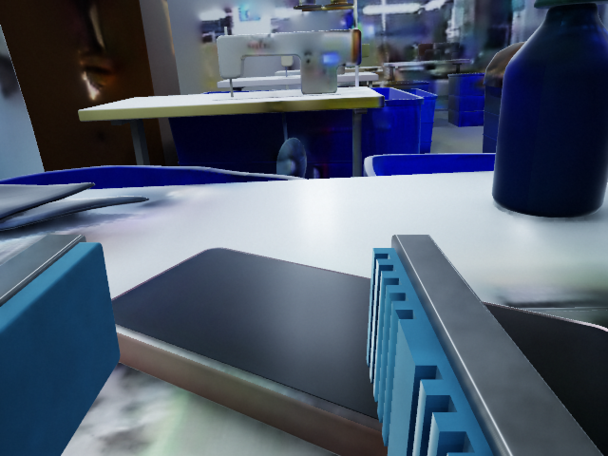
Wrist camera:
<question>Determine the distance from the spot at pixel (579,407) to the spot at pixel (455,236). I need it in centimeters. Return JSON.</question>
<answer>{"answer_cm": 16.1}</answer>
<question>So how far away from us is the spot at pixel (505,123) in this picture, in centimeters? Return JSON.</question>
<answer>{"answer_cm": 29.3}</answer>
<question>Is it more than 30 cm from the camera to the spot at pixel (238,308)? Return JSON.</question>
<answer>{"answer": false}</answer>
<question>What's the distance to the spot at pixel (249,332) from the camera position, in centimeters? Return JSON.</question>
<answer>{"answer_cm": 15.4}</answer>
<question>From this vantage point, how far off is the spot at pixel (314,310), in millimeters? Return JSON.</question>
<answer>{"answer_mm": 166}</answer>
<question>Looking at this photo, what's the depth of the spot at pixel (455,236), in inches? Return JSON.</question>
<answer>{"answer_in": 10.6}</answer>
